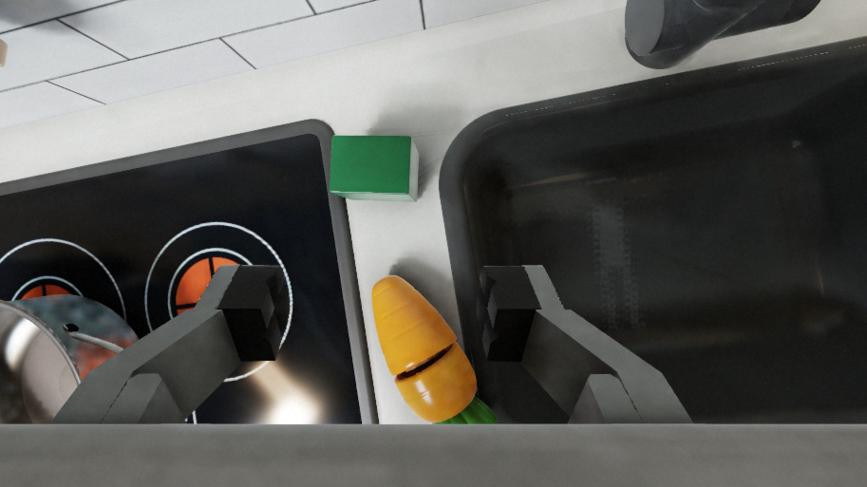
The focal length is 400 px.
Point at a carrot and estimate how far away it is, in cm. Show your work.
Position in the image: (406, 343)
Endpoints: (379, 341), (430, 304)
Apparent span = sqrt((430 - 379)^2 + (341 - 304)^2) = 63 px
Actual span: about 3.0 cm
Depth = focal length * actual span / apparent span = 400 * 3.0 / 63 = 19.0 cm
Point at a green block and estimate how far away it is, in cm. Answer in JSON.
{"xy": [376, 168], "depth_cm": 17.8}
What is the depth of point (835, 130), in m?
0.221
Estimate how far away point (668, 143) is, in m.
0.245
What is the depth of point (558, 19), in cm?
20.3
